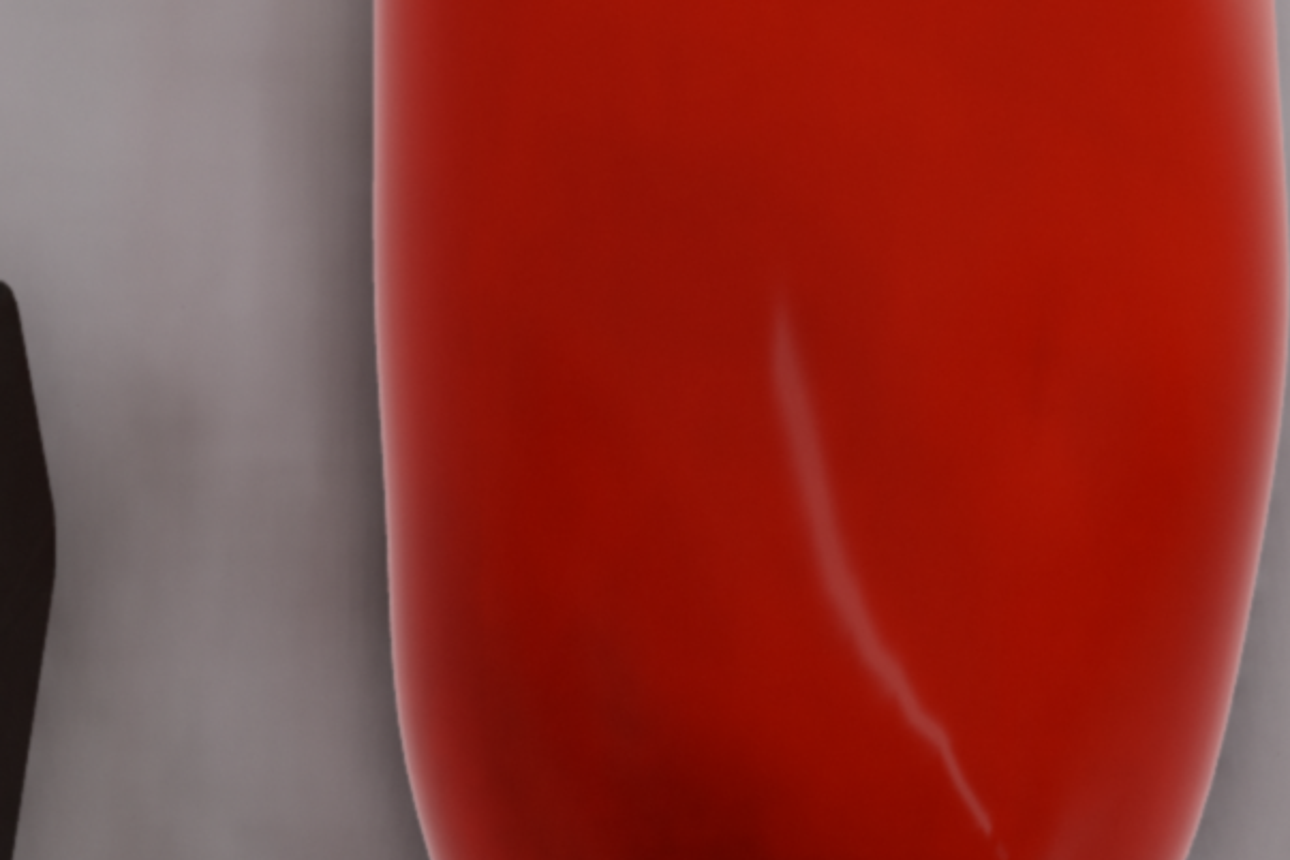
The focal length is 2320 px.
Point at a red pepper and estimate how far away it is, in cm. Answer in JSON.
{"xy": [672, 90], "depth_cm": 9.7}
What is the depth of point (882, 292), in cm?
9.5
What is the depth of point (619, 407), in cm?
9.6
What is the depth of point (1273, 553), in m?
0.14
